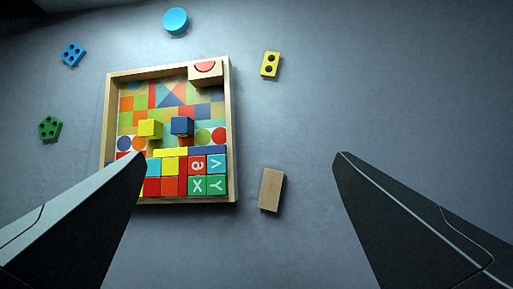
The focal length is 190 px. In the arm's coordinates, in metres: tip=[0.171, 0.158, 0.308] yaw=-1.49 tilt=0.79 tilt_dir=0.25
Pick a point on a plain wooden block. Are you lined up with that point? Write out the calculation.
Plain wooden block: at (275, 180)
Spot straight below the gripper: (263, 167)
Offset right in the picture ≈ 0.018 m
Offset up in the picture ≈ -0.020 m
Picture right, in the arm's axes = (cos(yaw), sin(yaw)) = (cos(-1.49), sin(-1.49)) = (0.081, -0.997)
Picture up, in the arm's axes = (-sin(yaw), cos(yaw)) = (0.997, 0.081)
Move = offset right × picture right + offset up × picture up = 0.018 × (0.081, -0.997) + (-0.020) × (0.997, 0.081) = (-0.018, -0.020) m
Target = tip + move = (0.171, 0.158) + (-0.018, -0.020) = (0.153, 0.138) m
Distance to move = √((-0.018)² + (-0.020)²) = 0.027 m
Lined up (within 0.02 m)? 0.027 ≥ 0.02, so no
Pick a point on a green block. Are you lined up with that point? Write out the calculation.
Green block: at (221, 182)
Spot straight below the gripper: (263, 167)
Offset right in the picture ≈ -0.060 m
Offset up in the picture ≈ -0.022 m
Picture right, in the arm's axes = (cos(yaw), sin(yaw)) = (cos(-1.49), sin(-1.49)) = (0.081, -0.997)
Picture up, in the arm's axes = (-sin(yaw), cos(yaw)) = (0.997, 0.081)
Move = offset right × picture right + offset up × picture up = -0.060 × (0.081, -0.997) + (-0.022) × (0.997, 0.081) = (-0.027, 0.058) m
Target = tip + move = (0.171, 0.158) + (-0.027, 0.058) = (0.144, 0.216) m
Distance to move = √((-0.027)² + 0.058²) = 0.064 m
Lined up (within 0.02 m)? 0.064 ≥ 0.02, so no
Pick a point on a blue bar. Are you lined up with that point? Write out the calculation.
Blue bar: at (204, 150)
Spot straight below the gripper: (263, 167)
Offset right in the picture ≈ -0.087 m
Offset up in the picture ≈ 0.026 m
Picture right, in the arm's axes = (cos(yaw), sin(yaw)) = (cos(-1.49), sin(-1.49)) = (0.081, -0.997)
Picture up, in the arm's axes = (-sin(yaw), cos(yaw)) = (0.997, 0.081)
Move = offset right × picture right + offset up × picture up = -0.087 × (0.081, -0.997) + 0.026 × (0.997, 0.081) = (0.019, 0.089) m
Target = tip + move = (0.171, 0.158) + (0.019, 0.089) = (0.190, 0.247) m
Distance to move = √(0.019² + 0.089²) = 0.091 m
Lined up (within 0.02 m)? 0.091 ≥ 0.02, so no
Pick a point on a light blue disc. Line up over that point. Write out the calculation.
Light blue disc: at (174, 27)
Spot straight below the gripper: (263, 167)
Offset right in the picture ≈ -0.161 m
Offset up in the picture ≈ 0.265 m
Picture right, in the arm's axes = (cos(yaw), sin(yaw)) = (cos(-1.49), sin(-1.49)) = (0.081, -0.997)
Picture up, in the arm's axes = (-sin(yaw), cos(yaw)) = (0.997, 0.081)
Move = offset right × picture right + offset up × picture up = -0.161 × (0.081, -0.997) + 0.265 × (0.997, 0.081) = (0.251, 0.182) m
Target = tip + move = (0.171, 0.158) + (0.251, 0.182) = (0.422, 0.340) m
Distance to move = √(0.251² + 0.182²) = 0.310 m
Already lined up (within 0.02 m)? 0.310 ≥ 0.02, so no
